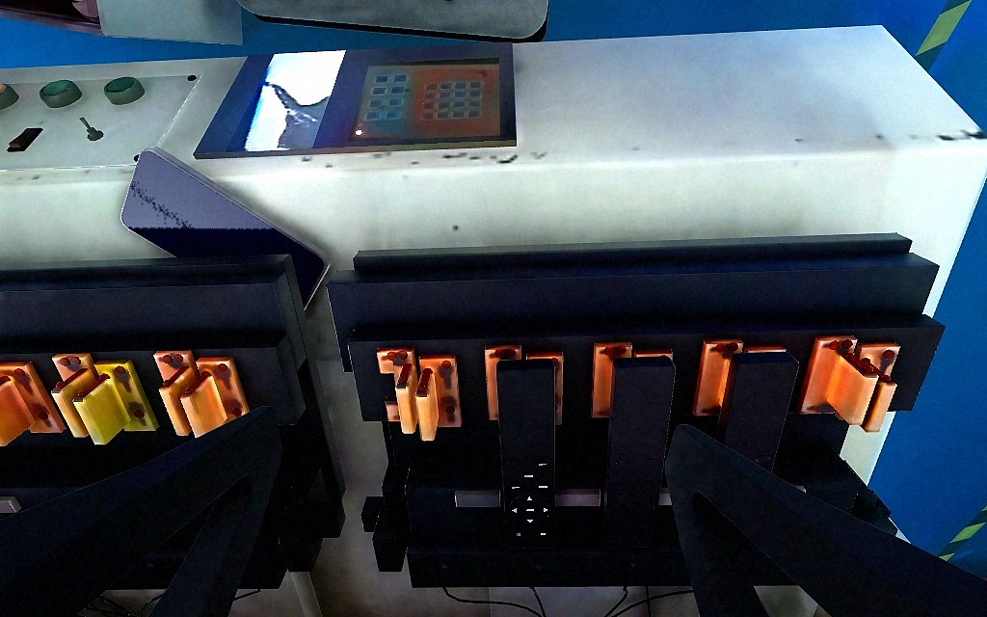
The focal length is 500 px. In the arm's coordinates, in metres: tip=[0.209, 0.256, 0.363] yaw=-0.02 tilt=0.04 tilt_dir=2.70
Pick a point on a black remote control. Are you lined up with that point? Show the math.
Black remote control: pixel (519, 412)
Spot straight below the gripper: (497, 177)
Offset right in the picture ≈ 0.022 m
Offset up in the picture ≈ -0.112 m
Picture right, in the arm's axes = (cos(yaw), sin(yaw)) = (cos(-0.02), sin(-0.02)) = (1.000, -0.020)
Picture up, in the arm's axes = (-sin(yaw), cos(yaw)) = (0.020, 1.000)
Move = offset right · picture right + offset up · picture up = 0.022 · (1.000, -0.020) + (-0.112) · (0.020, 1.000) = (0.020, -0.112) m
Goal = tip + move = (0.209, 0.256) + (0.020, -0.112) = (0.229, 0.144) m
Length of the move = √(0.020² + (-0.112)²) = 0.114 m
Lined up (within 0.02 m)? 0.114 ≥ 0.02, so no
